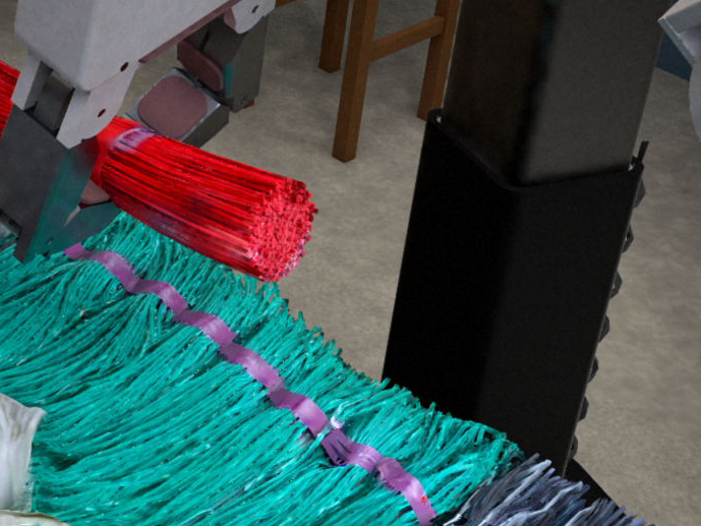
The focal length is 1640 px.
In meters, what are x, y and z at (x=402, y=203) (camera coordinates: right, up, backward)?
(0.090, 0.102, -2.827)

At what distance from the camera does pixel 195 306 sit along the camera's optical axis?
95.6cm

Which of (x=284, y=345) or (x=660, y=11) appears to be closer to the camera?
(x=284, y=345)

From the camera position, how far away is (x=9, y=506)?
0.780m

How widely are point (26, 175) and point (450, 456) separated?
10.53 inches

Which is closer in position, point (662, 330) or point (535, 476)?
point (535, 476)

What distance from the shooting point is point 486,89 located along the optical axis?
131.2 cm

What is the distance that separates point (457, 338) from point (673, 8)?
0.705 metres

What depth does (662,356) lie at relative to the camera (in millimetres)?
2538

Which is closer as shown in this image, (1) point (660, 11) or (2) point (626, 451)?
(1) point (660, 11)

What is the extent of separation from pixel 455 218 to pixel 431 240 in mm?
47

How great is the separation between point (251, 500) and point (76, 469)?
3.49 inches

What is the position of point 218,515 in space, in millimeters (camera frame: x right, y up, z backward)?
(-65, -123, -800)

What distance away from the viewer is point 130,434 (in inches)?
33.20

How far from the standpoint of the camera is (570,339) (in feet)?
4.671

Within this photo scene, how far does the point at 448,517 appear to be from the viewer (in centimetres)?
82.0

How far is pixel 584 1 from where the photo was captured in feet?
4.035
